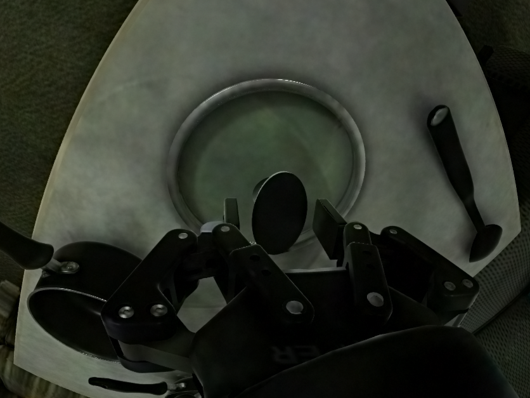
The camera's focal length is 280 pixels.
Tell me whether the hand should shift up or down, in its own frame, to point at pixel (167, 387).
Down.
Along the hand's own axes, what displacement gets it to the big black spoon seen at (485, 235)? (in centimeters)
Right by 28.0 cm / down by 5.9 cm / forward by 3.3 cm.
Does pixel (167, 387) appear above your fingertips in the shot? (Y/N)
N.
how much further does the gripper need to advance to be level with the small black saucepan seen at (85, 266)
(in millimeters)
~18 mm.
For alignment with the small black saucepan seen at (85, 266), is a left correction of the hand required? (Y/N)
Y.
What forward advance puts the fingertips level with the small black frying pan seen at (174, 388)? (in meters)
~0.095 m.
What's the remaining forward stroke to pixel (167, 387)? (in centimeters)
~8.3 cm.
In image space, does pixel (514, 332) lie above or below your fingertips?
Below.
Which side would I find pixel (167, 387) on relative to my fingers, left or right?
Left.
